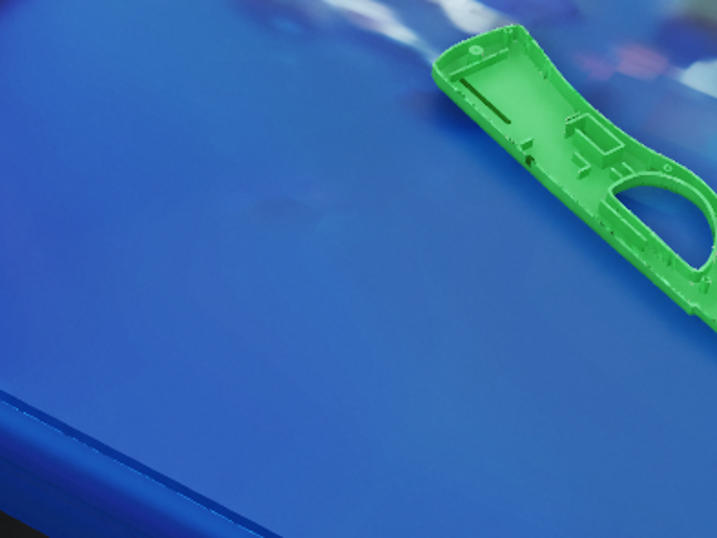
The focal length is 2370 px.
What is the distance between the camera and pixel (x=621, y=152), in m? 0.806 m
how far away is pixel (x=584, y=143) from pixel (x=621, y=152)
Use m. 0.013 m
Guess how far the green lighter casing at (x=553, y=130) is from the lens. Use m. 0.817 m
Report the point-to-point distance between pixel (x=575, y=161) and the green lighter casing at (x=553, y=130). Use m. 0.017 m
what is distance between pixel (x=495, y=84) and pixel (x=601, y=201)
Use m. 0.070 m
